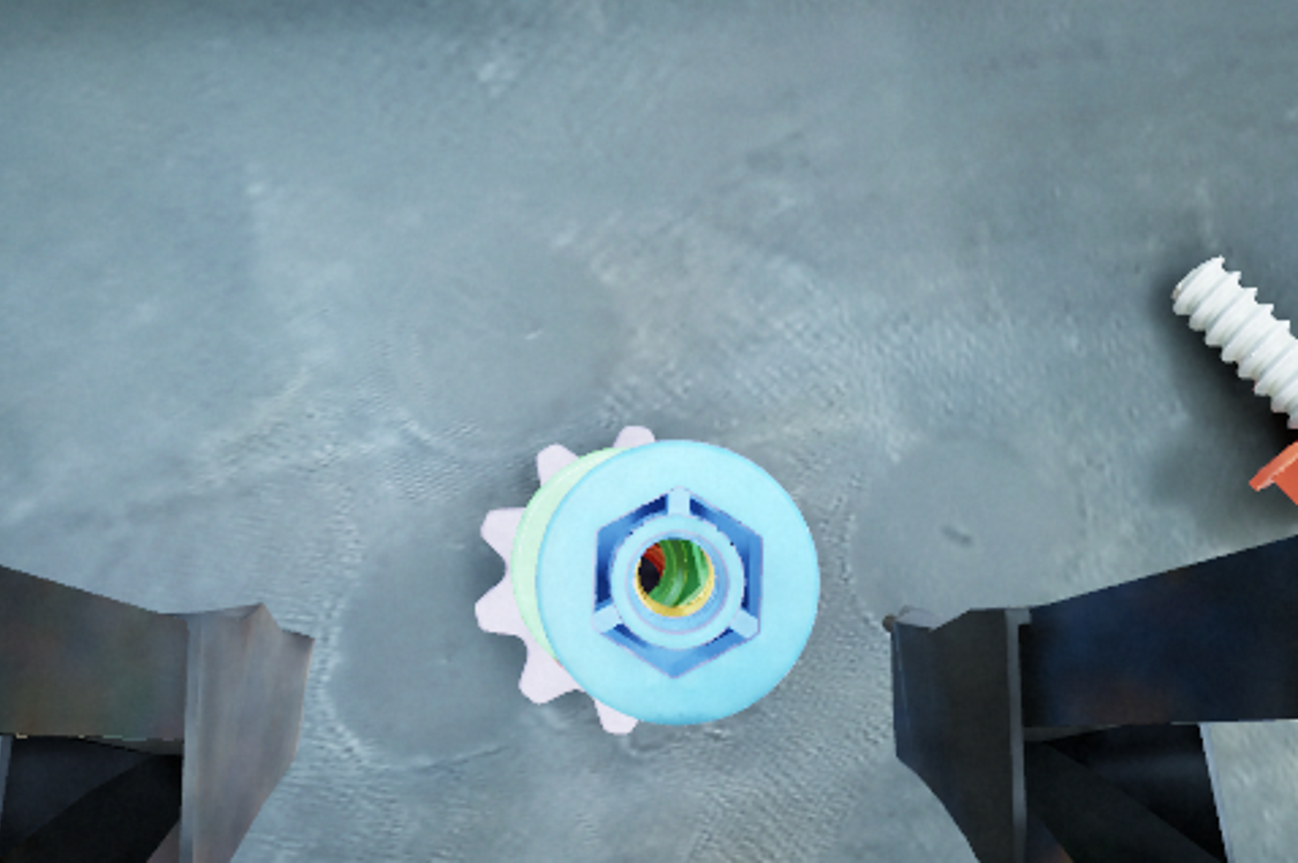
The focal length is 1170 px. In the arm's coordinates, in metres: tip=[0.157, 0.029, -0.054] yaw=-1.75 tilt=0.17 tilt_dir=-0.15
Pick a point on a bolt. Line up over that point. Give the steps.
Bolt: pixel (1201, 289)
Where the gripper would land: (604, 643)
Gap right in the picture ≈ 0.107 m
Gap up in the picture ≈ 0.054 m
Picture right, in the arm's axes = (cos(yaw), sin(yaw)) = (cos(-1.75), sin(-1.75)) = (-0.178, -0.984)
Picture up, in the arm's axes = (-sin(yaw), cos(yaw)) = (0.984, -0.178)
Move = gap right · picture right + gap up · picture up = 0.107 · (-0.178, -0.984) + 0.054 · (0.984, -0.178) = (0.034, -0.115) m
New position = tip + move = (0.157, 0.029) + (0.034, -0.115) = (0.191, -0.086) m
Length of the move = √(0.034² + (-0.115)²) = 0.120 m
Lined up before the move (within 0.02 m)? 0.120 ≥ 0.02, so no
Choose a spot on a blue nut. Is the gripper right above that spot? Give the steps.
Blue nut: pixel (734, 516)
Where the gripper would land: (604, 643)
Gap right in the picture ≈ 0.017 m
Gap up in the picture ≈ 0.015 m
Picture right, in the arm's axes = (cos(yaw), sin(yaw)) = (cos(-1.75), sin(-1.75)) = (-0.178, -0.984)
Picture up, in the arm's axes = (-sin(yaw), cos(yaw)) = (0.984, -0.178)
Move = gap right · picture right + gap up · picture up = 0.017 · (-0.178, -0.984) + 0.015 · (0.984, -0.178) = (0.012, -0.019) m
New position = tip + move = (0.157, 0.029) + (0.012, -0.019) = (0.169, 0.010) m
Length of the move = √(0.012² + (-0.019)²) = 0.022 m
Lined up (within 0.02 m)? 0.022 ≥ 0.02, so no
